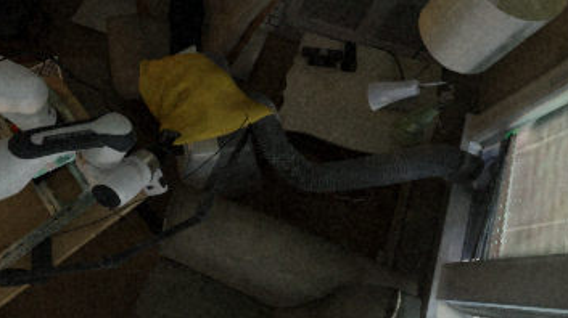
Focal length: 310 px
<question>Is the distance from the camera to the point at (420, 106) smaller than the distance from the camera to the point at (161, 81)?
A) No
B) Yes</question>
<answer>A</answer>
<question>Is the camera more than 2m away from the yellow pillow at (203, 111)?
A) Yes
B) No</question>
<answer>B</answer>
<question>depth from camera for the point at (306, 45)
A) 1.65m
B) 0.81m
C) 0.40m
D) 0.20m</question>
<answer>A</answer>
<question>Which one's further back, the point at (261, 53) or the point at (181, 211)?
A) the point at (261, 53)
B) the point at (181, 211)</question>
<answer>A</answer>
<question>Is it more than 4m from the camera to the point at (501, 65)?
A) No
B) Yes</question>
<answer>A</answer>
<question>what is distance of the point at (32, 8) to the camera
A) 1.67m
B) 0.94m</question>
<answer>A</answer>
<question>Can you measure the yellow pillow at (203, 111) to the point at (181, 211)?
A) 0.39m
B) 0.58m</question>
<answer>A</answer>
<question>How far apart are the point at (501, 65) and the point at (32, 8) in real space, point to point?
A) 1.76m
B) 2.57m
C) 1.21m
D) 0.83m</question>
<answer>B</answer>
